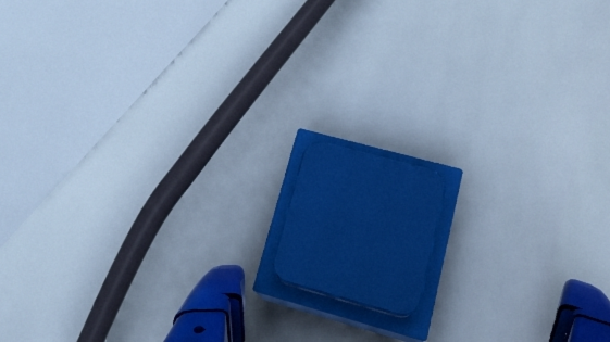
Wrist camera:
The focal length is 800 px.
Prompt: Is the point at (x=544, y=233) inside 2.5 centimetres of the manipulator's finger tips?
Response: no

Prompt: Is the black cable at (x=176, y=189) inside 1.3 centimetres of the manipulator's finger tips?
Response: no

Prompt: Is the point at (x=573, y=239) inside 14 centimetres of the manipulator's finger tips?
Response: yes

